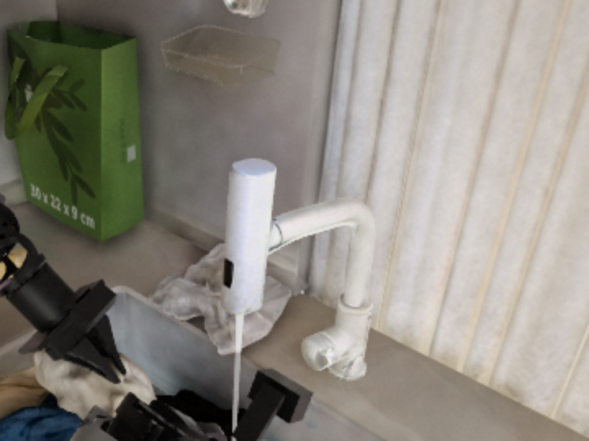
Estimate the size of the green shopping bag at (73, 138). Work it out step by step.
Real size ≈ 34.0 cm
Edges: (68, 23), (77, 230)
Size in pixels = √((77 - 68)² + (230 - 23)²) = 207 px
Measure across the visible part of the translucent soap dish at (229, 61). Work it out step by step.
Real size ≈ 14.8 cm
Edges: (163, 42), (276, 68)
Size in pixels = √((276 - 163)² + (68 - 42)²) = 116 px
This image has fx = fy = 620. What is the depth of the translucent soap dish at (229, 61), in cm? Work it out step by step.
Distance from the camera = focal length × real size / size in pixels = 620 × 14.8 / 116 = 79.1 cm
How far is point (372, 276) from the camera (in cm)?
82.5
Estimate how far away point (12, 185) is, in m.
1.09
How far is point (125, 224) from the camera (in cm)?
100.3
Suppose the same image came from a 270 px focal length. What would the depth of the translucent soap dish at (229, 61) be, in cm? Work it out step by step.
Distance from the camera = focal length × real size / size in pixels = 270 × 14.8 / 116 = 34.4 cm
